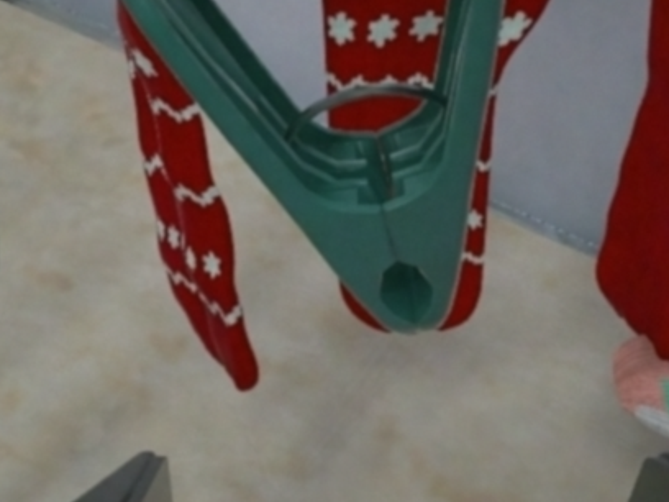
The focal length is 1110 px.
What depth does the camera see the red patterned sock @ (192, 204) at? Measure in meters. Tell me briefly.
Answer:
From the viewpoint of this photo, the red patterned sock @ (192, 204) is 0.489 meters away.
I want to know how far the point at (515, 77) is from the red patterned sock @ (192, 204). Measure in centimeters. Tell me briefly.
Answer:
The straight-line distance between the point at (515, 77) and the red patterned sock @ (192, 204) is 28.6 centimeters.
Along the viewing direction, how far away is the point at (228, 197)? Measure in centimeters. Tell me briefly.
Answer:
The camera is separated from the point at (228, 197) by 79.2 centimeters.
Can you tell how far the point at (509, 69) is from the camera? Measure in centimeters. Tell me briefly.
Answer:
The point at (509, 69) has a depth from the camera of 69.8 centimeters.
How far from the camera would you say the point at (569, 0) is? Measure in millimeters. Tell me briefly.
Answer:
The distance from the camera to the point at (569, 0) is 638 millimeters.
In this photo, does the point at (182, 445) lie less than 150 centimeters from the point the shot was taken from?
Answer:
yes
